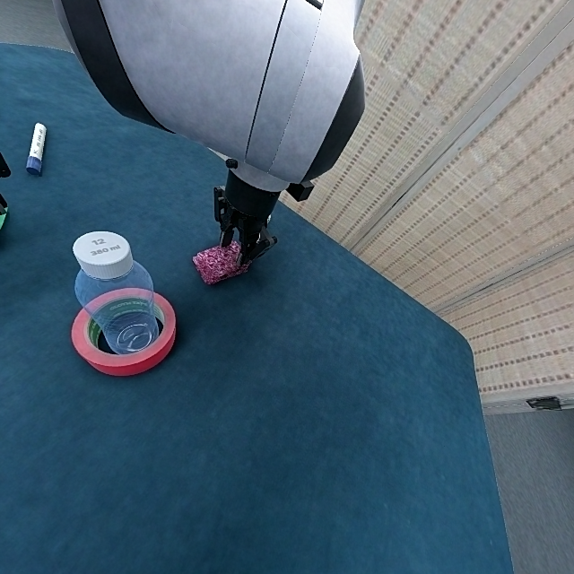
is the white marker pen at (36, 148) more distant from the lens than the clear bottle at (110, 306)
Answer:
Yep.
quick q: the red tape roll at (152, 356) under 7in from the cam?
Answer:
Nope.
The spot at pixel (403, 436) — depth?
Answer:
14.8in.
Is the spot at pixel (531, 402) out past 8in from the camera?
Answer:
Yep.
